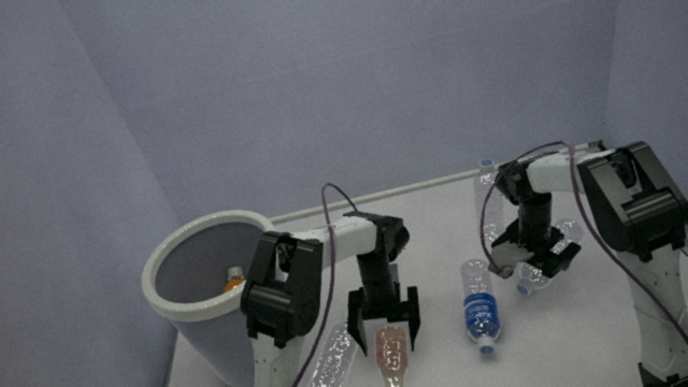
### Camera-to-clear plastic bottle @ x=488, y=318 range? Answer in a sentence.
The clear plastic bottle @ x=488, y=318 appears at a camera distance of 953mm.

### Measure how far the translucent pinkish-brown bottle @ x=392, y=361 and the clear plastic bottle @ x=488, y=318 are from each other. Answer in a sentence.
The distance of the translucent pinkish-brown bottle @ x=392, y=361 from the clear plastic bottle @ x=488, y=318 is about 197mm.

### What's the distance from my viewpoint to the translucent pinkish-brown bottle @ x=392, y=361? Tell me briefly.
The translucent pinkish-brown bottle @ x=392, y=361 sits 931mm from the camera.

